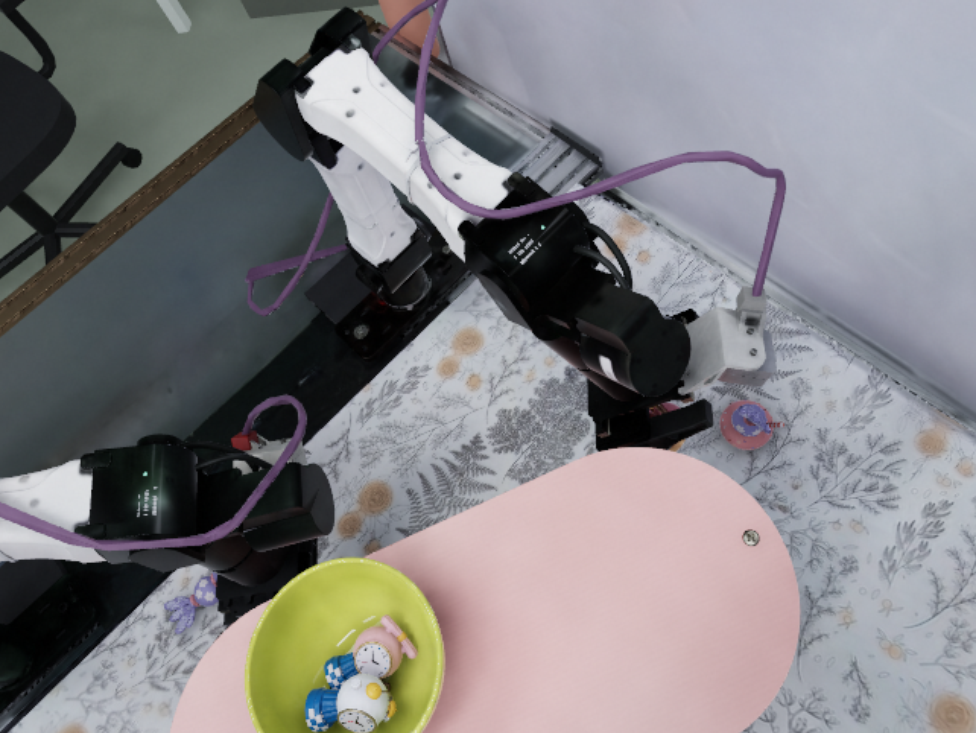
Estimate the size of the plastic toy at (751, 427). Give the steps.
Actual size ~ 5.4 cm
Opposite edges: (728, 404), (766, 442)
Size in the image = sqrt((766 - 728)**2 + (442 - 404)**2) = 54 px
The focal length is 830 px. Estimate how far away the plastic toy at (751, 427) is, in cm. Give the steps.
Depth = focal length * actual size / size in the image = 830 * 5.4 / 54 = 83.0 cm
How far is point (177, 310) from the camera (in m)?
1.137
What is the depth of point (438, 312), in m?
1.055
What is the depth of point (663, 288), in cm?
100.0
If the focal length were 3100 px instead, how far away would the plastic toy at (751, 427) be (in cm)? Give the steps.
Depth = focal length * actual size / size in the image = 3100 * 5.4 / 54 = 310.0 cm
